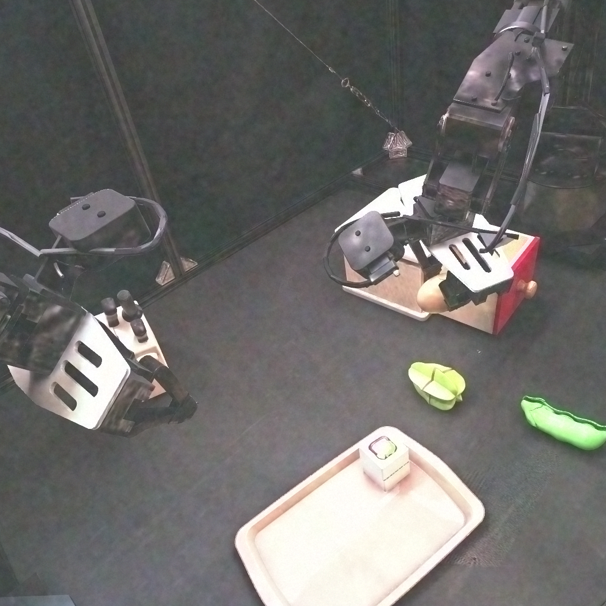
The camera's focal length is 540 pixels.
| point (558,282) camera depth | 0.787 meters |
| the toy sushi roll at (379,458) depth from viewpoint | 0.545 meters |
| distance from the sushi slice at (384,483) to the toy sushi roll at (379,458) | 0.030 meters |
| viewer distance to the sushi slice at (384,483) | 0.552 meters |
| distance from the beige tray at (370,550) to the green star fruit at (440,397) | 0.188 meters |
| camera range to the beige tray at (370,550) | 0.515 meters |
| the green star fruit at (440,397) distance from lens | 0.613 meters |
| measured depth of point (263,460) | 0.618 meters |
